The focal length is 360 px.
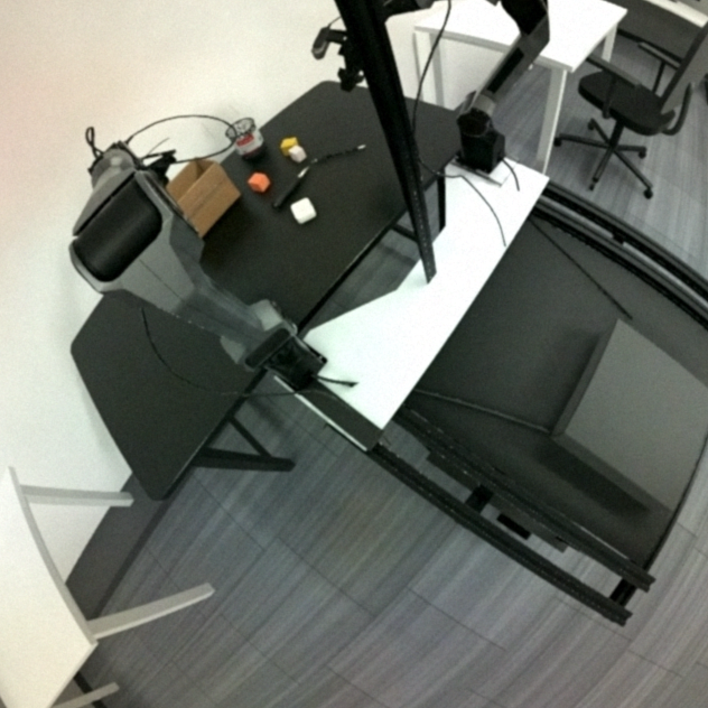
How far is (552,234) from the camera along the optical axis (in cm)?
63.9

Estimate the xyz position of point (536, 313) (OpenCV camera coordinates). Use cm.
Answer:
(33.5, -7.5, 59.9)

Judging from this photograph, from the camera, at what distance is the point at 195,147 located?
0.846 meters

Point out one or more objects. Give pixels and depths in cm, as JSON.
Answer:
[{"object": "black mesh pen holder", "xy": [249, 148], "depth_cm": 83.7}]

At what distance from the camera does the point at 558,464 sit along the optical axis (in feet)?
1.673

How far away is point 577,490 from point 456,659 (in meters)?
1.032

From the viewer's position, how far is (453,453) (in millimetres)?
541

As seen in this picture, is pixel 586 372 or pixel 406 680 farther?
pixel 406 680

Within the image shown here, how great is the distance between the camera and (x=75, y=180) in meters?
0.627

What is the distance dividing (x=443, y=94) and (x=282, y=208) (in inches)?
49.12

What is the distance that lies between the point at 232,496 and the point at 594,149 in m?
2.614

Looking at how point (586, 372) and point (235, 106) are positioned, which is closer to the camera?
point (586, 372)

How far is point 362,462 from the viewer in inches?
50.99

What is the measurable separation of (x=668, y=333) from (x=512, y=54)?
1.937 ft

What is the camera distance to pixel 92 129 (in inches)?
11.91

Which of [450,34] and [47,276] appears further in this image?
[450,34]

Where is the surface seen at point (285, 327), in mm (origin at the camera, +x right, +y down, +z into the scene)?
(-96, -37, 492)

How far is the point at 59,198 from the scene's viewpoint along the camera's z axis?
24.32 inches
